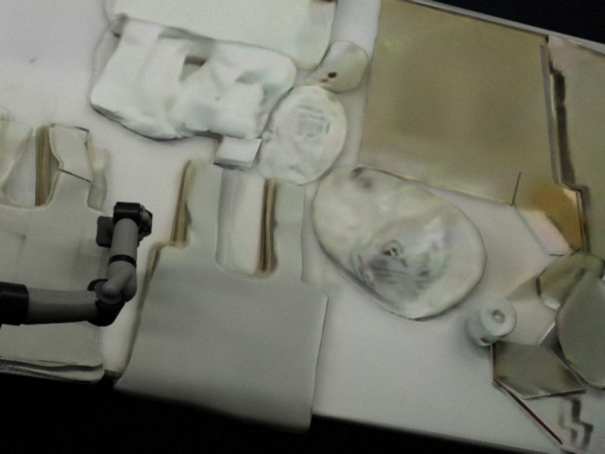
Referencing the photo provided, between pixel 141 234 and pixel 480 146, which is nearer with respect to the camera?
pixel 141 234

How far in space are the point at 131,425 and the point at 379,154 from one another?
107.4cm

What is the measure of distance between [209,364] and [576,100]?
1.304 metres

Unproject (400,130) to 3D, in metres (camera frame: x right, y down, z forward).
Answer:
(0.258, -0.254, 4.792)

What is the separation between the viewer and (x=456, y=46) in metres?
4.922

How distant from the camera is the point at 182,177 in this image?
180.15 inches

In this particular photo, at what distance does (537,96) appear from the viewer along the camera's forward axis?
4.955 metres

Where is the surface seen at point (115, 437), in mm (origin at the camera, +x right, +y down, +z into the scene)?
(-523, 587, 5089)

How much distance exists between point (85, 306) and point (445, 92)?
55.59 inches

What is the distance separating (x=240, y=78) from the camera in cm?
463.6

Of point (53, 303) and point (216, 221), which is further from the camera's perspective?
point (216, 221)

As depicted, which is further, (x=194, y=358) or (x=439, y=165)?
(x=439, y=165)

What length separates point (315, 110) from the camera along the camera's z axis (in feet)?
15.384

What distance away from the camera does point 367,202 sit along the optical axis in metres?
4.656

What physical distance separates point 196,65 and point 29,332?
828mm

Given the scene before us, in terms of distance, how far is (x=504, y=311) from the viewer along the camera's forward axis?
4637 millimetres

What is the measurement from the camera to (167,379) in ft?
14.379
